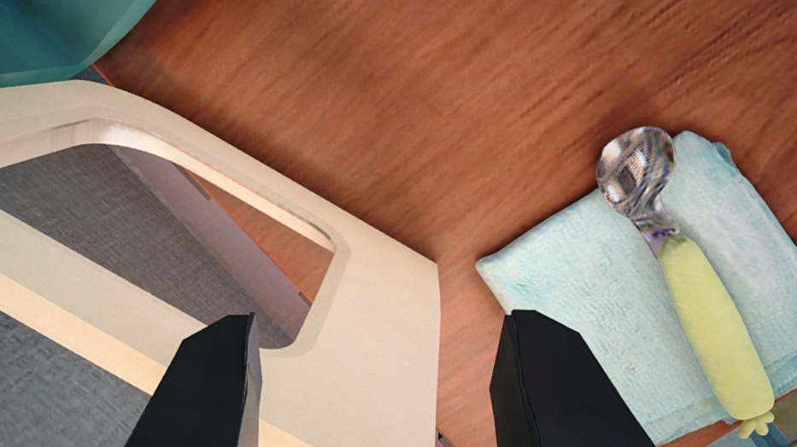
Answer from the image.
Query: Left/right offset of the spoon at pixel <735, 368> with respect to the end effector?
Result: 5.7 inches right
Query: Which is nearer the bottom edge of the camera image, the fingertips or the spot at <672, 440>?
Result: the spot at <672, 440>
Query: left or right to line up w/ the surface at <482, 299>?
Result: right
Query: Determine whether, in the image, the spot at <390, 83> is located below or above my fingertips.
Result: above
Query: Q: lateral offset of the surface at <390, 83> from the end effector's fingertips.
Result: 0.3 inches right
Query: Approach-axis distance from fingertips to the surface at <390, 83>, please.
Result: about 6.7 inches
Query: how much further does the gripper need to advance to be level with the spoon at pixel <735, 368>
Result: about 3.4 inches
